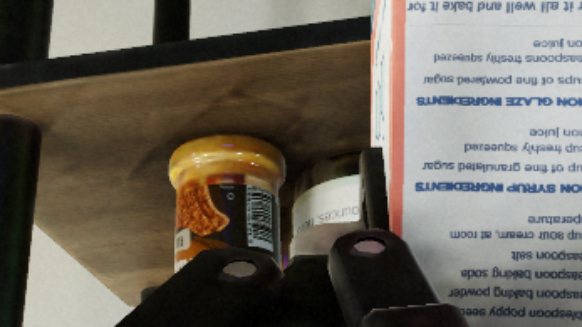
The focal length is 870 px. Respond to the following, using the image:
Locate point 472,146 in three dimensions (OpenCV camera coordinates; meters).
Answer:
(0.027, -0.003, 0.130)

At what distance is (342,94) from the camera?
381 mm

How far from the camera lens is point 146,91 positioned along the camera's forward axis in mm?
373

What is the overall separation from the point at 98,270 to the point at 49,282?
0.23 m

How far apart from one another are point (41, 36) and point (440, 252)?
0.33 meters

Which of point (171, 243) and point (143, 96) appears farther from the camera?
point (171, 243)

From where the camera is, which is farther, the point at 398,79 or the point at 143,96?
the point at 143,96

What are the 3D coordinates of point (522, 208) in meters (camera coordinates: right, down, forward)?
(0.034, 0.007, 0.128)

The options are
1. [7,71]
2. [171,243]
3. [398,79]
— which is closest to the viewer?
[398,79]

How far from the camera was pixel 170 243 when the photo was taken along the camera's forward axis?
52.3 centimetres

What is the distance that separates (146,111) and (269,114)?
0.177 ft

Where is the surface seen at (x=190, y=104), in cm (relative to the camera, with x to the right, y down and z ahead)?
(-4.4, -2.6, 38.4)

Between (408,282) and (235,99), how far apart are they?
0.901ft

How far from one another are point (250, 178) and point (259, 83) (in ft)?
0.17

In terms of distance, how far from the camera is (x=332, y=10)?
836 millimetres

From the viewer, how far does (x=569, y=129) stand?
0.424ft

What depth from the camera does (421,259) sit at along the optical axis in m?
0.13

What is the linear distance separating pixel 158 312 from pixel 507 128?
0.192 feet

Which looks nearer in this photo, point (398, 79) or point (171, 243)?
point (398, 79)

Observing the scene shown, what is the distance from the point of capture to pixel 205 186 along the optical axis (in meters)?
0.40

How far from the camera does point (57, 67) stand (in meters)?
0.37

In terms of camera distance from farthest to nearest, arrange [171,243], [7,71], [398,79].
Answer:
[171,243] → [7,71] → [398,79]

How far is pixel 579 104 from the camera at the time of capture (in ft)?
0.43
